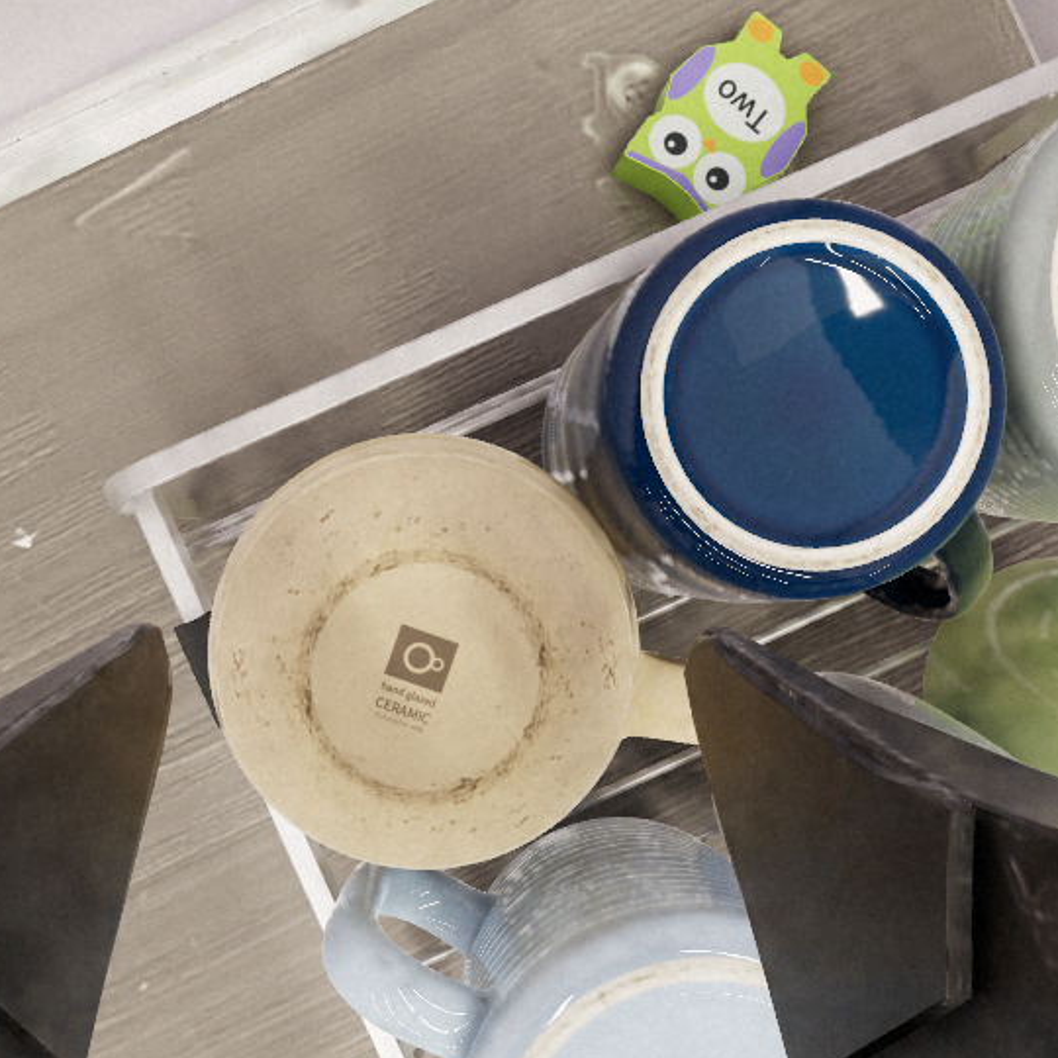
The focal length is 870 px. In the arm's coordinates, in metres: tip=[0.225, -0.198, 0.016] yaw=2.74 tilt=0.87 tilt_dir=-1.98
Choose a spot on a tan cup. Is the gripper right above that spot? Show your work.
Tan cup: at (359, 688)
Where the gripper would land: (429, 606)
Gap right in the picture ≈ -0.014 m
Gap up in the picture ≈ -0.016 m
Picture right, in the arm's axes = (cos(yaw), sin(yaw)) = (cos(2.74), sin(2.74)) = (-0.920, 0.391)
Picture up, in the arm's axes = (-sin(yaw), cos(yaw)) = (-0.391, -0.920)
Move = gap right × picture right + gap up × picture up = -0.014 × (-0.920, 0.391) + (-0.016) × (-0.391, -0.920) = (0.019, 0.009) m
Target = tip + move = (0.225, -0.198) + (0.019, 0.009) = (0.244, -0.189) m
Distance to move = √(0.019² + 0.009²) = 0.021 m
Lined up (within 0.02 m)? 0.021 ≥ 0.02, so no
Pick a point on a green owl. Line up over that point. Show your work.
Green owl: at (692, 149)
Where the gripper would land: (429, 606)
Gap right in the picture ≈ 0.089 m
Gap up in the picture ≈ 0.140 m
Picture right, in the arm's axes = (cos(yaw), sin(yaw)) = (cos(2.74), sin(2.74)) = (-0.920, 0.391)
Picture up, in the arm's axes = (-sin(yaw), cos(yaw)) = (-0.391, -0.920)
Move = gap right × picture right + gap up × picture up = 0.089 × (-0.920, 0.391) + 0.140 × (-0.391, -0.920) = (-0.137, -0.094) m
Target = tip + move = (0.225, -0.198) + (-0.137, -0.094) = (0.088, -0.292) m
Distance to move = √((-0.137)² + (-0.094)²) = 0.166 m
Lined up to begin with (within 0.02 m)? 0.166 ≥ 0.02, so no
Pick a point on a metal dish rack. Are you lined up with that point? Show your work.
Metal dish rack: at (165, 537)
Where the gripper would land: (429, 606)
Gap right in the picture ≈ -0.070 m
Gap up in the picture ≈ 0.015 m
Picture right, in the arm's axes = (cos(yaw), sin(yaw)) = (cos(2.74), sin(2.74)) = (-0.920, 0.391)
Picture up, in the arm's axes = (-sin(yaw), cos(yaw)) = (-0.391, -0.920)
Move = gap right × picture right + gap up × picture up = -0.070 × (-0.920, 0.391) + 0.015 × (-0.391, -0.920) = (0.059, -0.041) m
Target = tip + move = (0.225, -0.198) + (0.059, -0.041) = (0.284, -0.239) m
Distance to move = √(0.059² + (-0.041)²) = 0.072 m
Lined up (within 0.02 m)? 0.072 ≥ 0.02, so no
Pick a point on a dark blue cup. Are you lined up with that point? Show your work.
Dark blue cup: at (835, 386)
Where the gripper would land: (429, 606)
Gap right in the picture ≈ 0.083 m
Gap up in the picture ≈ 0.043 m
Picture right, in the arm's axes = (cos(yaw), sin(yaw)) = (cos(2.74), sin(2.74)) = (-0.920, 0.391)
Picture up, in the arm's axes = (-sin(yaw), cos(yaw)) = (-0.391, -0.920)
Move = gap right × picture right + gap up × picture up = 0.083 × (-0.920, 0.391) + 0.043 × (-0.391, -0.920) = (-0.093, -0.007) m
Target = tip + move = (0.225, -0.198) + (-0.093, -0.007) = (0.132, -0.205) m
Distance to move = √((-0.093)² + (-0.007)²) = 0.093 m
Lined up (within 0.02 m)? 0.093 ≥ 0.02, so no
